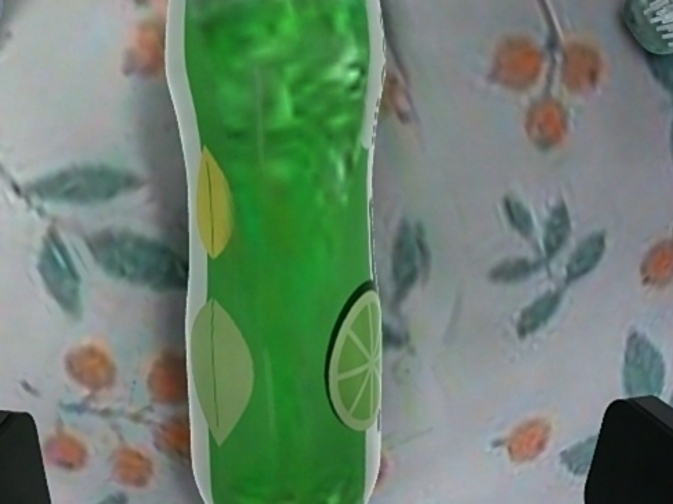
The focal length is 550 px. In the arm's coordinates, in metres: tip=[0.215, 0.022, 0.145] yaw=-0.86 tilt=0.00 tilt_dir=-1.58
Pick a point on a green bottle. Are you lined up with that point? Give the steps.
Green bottle: pixel (282, 195)
Spot straight below the gripper: (301, 328)
Offset right in the image ≈ -0.005 m
Offset up in the image ≈ 0.033 m
Image right, in the arm's axes = (cos(yaw), sin(yaw)) = (cos(-0.86), sin(-0.86)) = (0.652, -0.758)
Image up, in the arm's axes = (-sin(yaw), cos(yaw)) = (0.758, 0.652)
Move = offset right × image right + offset up × image up = -0.005 × (0.652, -0.758) + 0.033 × (0.758, 0.652) = (0.022, 0.025) m
New position = tip + move = (0.215, 0.022) + (0.022, 0.025) = (0.237, 0.047) m
Length of the move = √(0.022² + 0.025²) = 0.033 m
Lined up (within 0.02 m)? 0.033 ≥ 0.02, so no
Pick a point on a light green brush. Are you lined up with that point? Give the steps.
Light green brush: pixel (669, 29)
Spot straight below the gripper: (301, 328)
Offset right in the image ≈ 0.160 m
Offset up in the image ≈ 0.105 m
Image right, in the arm's axes = (cos(yaw), sin(yaw)) = (cos(-0.86), sin(-0.86)) = (0.652, -0.758)
Image up, in the arm's axes = (-sin(yaw), cos(yaw)) = (0.758, 0.652)
Move = offset right × image right + offset up × image up = 0.160 × (0.652, -0.758) + 0.105 × (0.758, 0.652) = (0.184, -0.053) m
New position = tip + move = (0.215, 0.022) + (0.184, -0.053) = (0.399, -0.031) m
Length of the move = √(0.184² + (-0.053)²) = 0.191 m
Lined up (within 0.02 m)? 0.191 ≥ 0.02, so no
